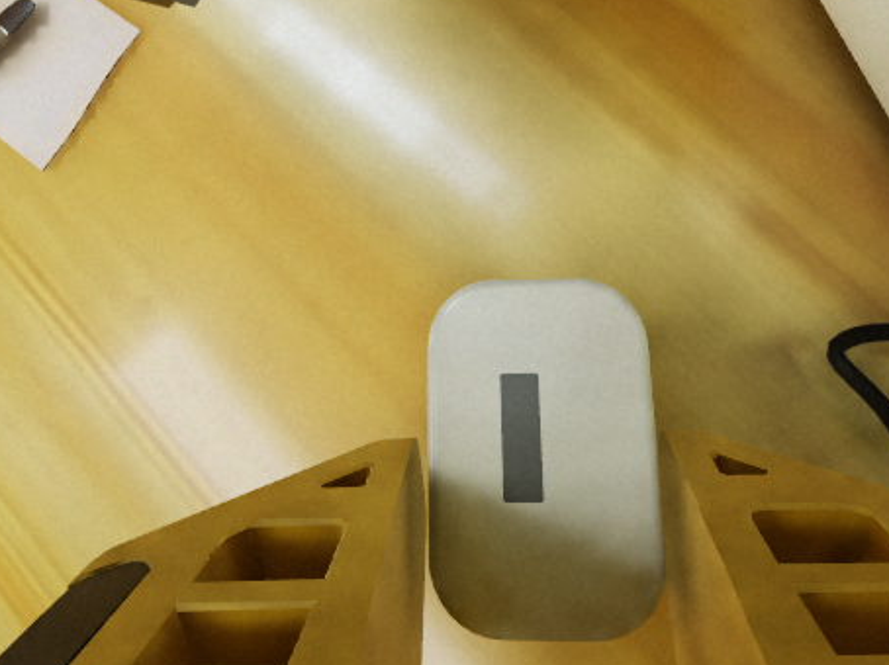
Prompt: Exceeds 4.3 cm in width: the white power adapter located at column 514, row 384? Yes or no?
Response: no

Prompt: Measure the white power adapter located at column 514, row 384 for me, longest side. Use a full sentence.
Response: The maximum extent of the white power adapter located at column 514, row 384 is roughly 3.7 cm.

